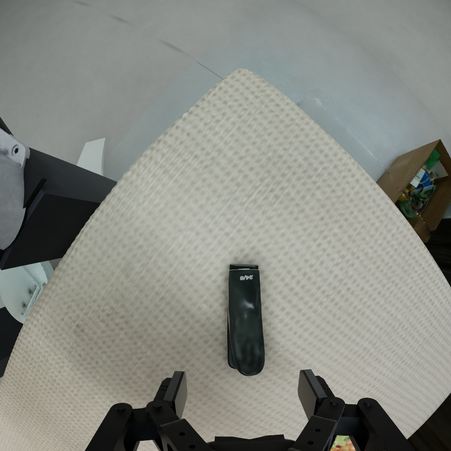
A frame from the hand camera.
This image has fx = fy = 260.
How far forward must the end effector still travel before its fingertips draw level with the black stapler at (240, 276)? No need to be exact.
=> 9 cm.
Along the approach direction, how far must the gripper still advance to reach point (20, 261)? No need to be exact.
=> 16 cm.
How far left or right of the fingertips is point (20, 261)? No need to be exact.
=> 33 cm left.
How far must I translate sideways so my jaws align with point (440, 363)? No need to be exact.
=> 32 cm right.
Quick sanity check: is point (85, 204) closer than 90 cm to the end effector tips?
=> Yes.
What distance is point (440, 363) from the camera at? No need to be exact.
=> 30 cm.
What's the image-vertical offset of the black stapler at (240, 276) from the gripper's line in the wrist camera? No need to be exact.
=> 6 cm up.
